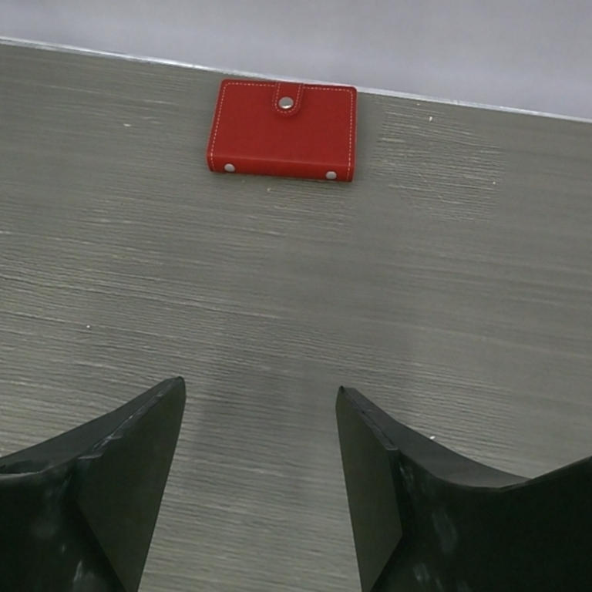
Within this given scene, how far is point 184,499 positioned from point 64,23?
0.42 metres

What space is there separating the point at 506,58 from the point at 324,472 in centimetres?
34.5

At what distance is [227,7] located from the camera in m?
0.33

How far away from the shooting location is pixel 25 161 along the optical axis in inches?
12.07

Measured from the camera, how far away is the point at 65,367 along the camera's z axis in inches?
9.71

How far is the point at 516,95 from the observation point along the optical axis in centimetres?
35.6

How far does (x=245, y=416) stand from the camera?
0.24 m

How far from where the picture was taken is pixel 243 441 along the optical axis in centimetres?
23.1

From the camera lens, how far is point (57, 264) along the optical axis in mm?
274

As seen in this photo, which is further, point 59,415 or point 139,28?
point 139,28

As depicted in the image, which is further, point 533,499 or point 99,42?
point 99,42

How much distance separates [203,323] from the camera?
258mm

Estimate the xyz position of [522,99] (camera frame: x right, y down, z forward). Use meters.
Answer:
(0.200, -0.174, 0.358)

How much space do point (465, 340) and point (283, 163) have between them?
170 mm

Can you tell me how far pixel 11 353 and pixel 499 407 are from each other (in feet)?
0.98

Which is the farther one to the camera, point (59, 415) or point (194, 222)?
point (194, 222)

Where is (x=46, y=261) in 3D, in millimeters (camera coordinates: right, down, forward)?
(-169, -23, 274)
